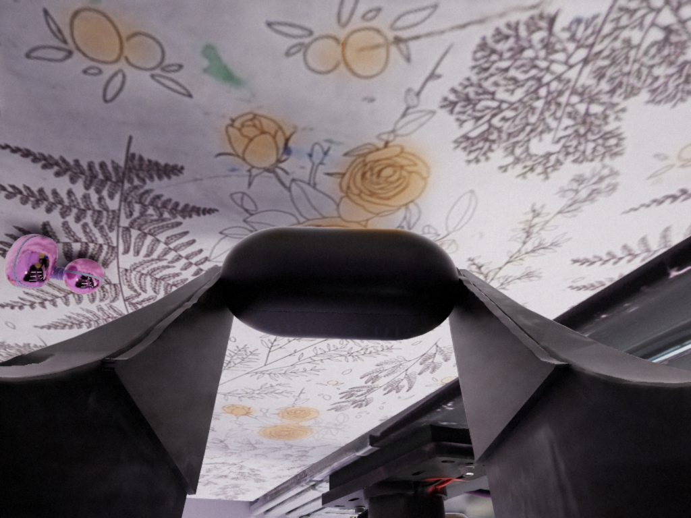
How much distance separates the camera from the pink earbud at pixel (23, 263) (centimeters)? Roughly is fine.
About 15 centimeters.
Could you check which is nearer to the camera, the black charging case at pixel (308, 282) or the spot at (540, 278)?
The black charging case at pixel (308, 282).
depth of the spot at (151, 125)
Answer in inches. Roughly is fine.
About 5 inches.
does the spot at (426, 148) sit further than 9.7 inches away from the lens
No.
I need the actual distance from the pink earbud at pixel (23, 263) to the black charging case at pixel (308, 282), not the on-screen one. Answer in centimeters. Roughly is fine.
About 10 centimeters.
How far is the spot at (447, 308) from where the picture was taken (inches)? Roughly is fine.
About 5 inches.
